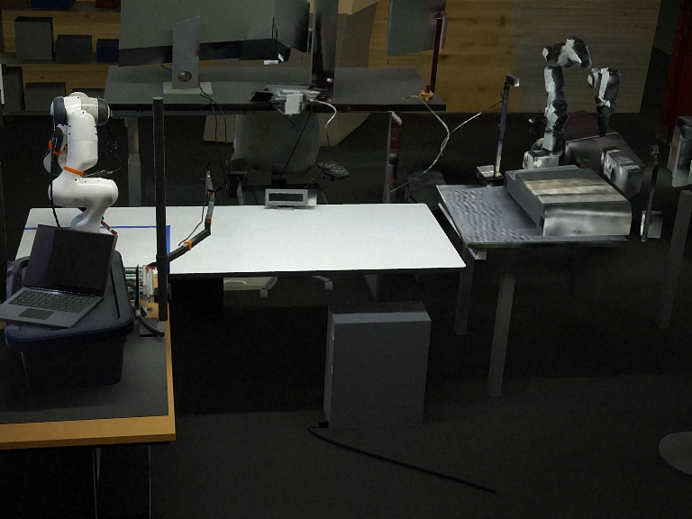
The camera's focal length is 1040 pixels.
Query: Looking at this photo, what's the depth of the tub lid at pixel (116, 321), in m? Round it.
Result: 3.3 m
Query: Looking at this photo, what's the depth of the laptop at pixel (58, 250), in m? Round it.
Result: 3.6 m
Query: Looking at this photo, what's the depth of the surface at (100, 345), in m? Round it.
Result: 3.3 m
